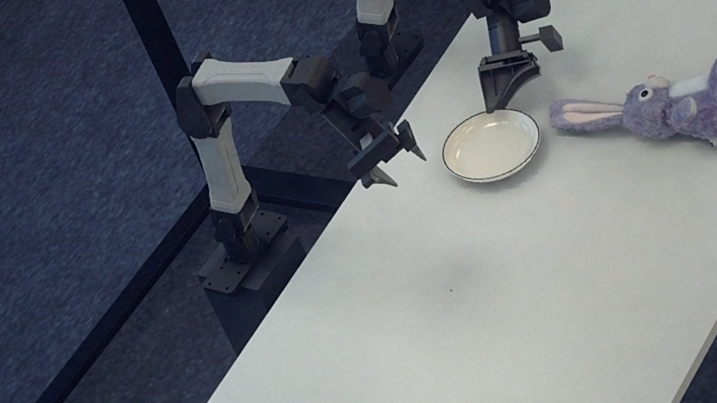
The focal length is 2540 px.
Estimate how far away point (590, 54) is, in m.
4.742
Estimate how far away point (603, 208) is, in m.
4.447
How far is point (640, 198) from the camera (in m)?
4.440
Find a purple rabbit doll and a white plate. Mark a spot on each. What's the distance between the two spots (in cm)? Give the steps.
Purple rabbit doll: pixel (647, 104), depth ≈ 446.4 cm
White plate: pixel (504, 152), depth ≈ 460.3 cm
Offset across the image ≈ 26.1 cm
Depth offset = 460.3 − 446.4 = 13.9 cm
Straight-line distance = √(offset across the image² + depth offset²) = √(26.1² + 13.9²) = 29.6 cm
